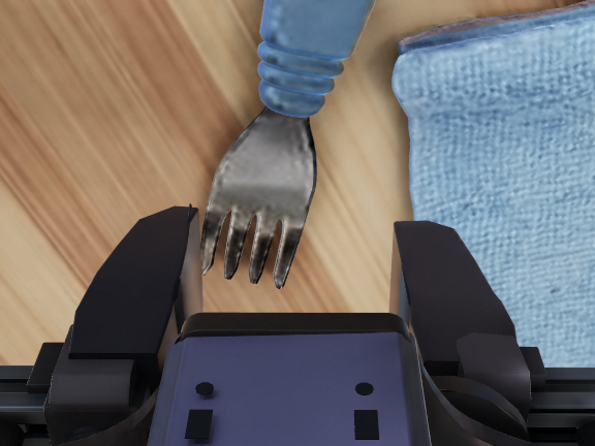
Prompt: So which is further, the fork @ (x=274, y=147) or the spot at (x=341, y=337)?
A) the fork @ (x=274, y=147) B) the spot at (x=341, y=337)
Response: A

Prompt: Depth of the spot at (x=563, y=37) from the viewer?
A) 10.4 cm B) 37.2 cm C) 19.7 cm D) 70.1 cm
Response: C

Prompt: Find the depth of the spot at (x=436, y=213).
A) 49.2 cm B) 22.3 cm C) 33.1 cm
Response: B

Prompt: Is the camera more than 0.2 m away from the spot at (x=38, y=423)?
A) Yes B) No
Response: B

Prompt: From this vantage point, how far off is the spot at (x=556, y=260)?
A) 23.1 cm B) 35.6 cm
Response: A

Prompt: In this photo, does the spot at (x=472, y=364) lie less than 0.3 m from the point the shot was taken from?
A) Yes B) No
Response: A

